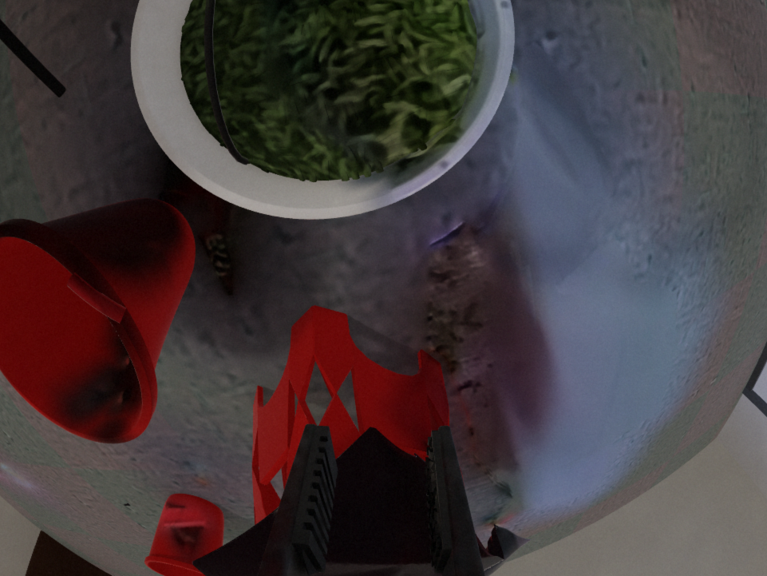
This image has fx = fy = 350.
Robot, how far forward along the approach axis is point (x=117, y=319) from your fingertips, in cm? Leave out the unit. 13.5
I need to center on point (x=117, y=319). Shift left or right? left
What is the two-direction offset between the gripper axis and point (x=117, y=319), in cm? left by 24.3, down by 4.7
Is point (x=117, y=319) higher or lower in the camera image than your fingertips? higher
